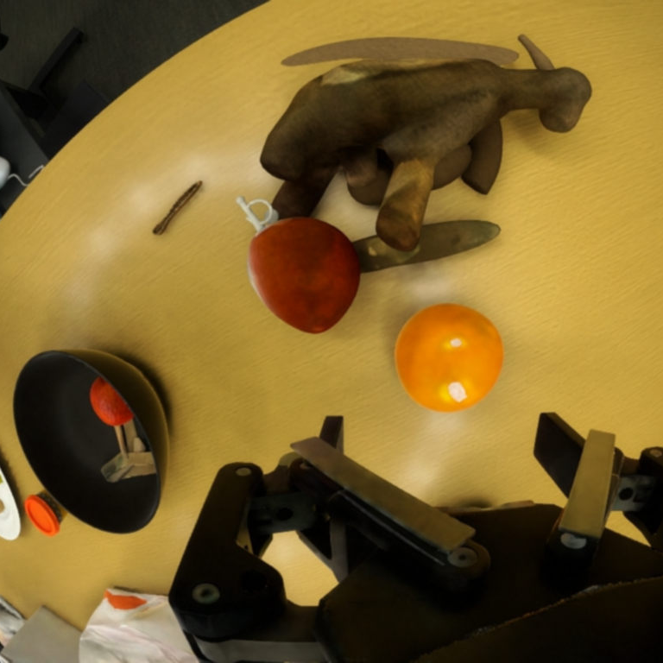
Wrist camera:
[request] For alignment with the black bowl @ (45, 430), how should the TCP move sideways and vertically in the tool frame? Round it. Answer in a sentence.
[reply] I'd say 35 cm left and 7 cm down.
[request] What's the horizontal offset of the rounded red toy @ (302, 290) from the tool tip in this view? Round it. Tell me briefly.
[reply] Probably 7 cm left.
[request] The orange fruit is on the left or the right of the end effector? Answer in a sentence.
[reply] I'm going with right.
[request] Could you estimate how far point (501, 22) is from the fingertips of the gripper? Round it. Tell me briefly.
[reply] About 33 cm.
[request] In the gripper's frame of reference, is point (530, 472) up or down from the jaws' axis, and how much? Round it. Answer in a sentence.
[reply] It's 12 cm down in the gripper's frame.
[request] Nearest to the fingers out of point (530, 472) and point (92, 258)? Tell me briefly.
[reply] point (530, 472)
